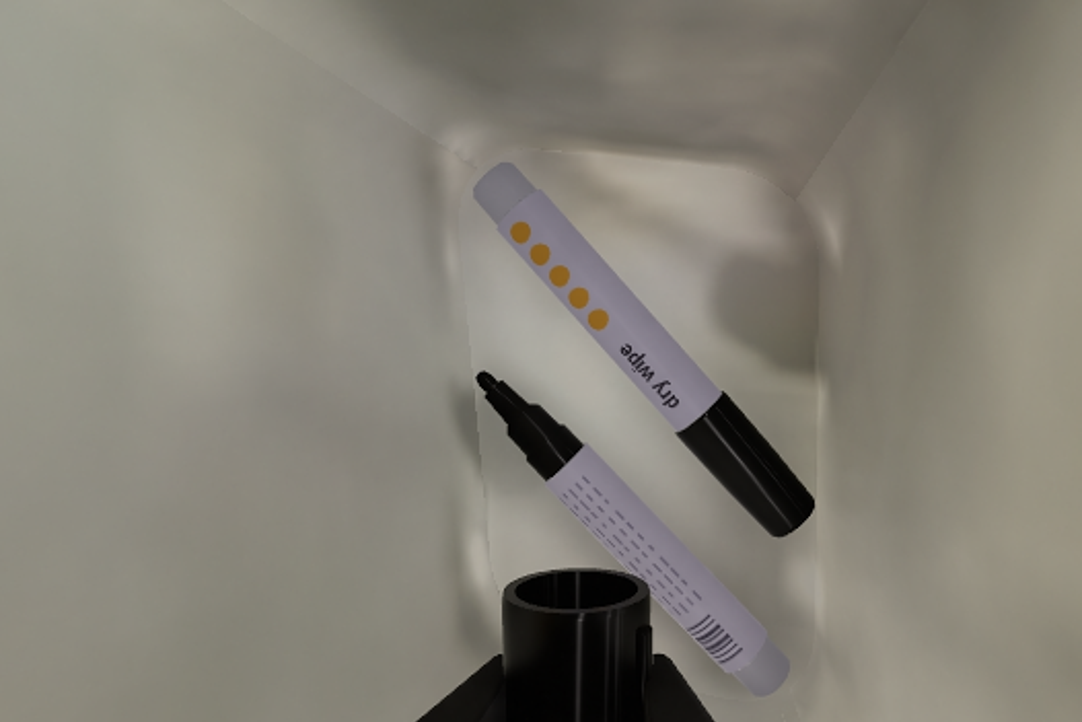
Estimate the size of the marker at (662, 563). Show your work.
True size ≈ 12.2 cm
Edge pixels: (477, 372), (781, 686)
Size in the image = √((781 - 477)² + (686 - 372)²) = 437 px
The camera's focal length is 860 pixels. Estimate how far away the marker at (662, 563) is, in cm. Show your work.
Distance from the camera = focal length × true size / size in the image = 860 × 12.2 / 437 = 24.0 cm
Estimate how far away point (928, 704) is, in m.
0.155
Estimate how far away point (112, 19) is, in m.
0.126
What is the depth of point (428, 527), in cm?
21.7
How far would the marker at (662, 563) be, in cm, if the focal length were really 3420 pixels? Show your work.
Distance from the camera = focal length × true size / size in the image = 3420 × 12.2 / 437 = 95.5 cm
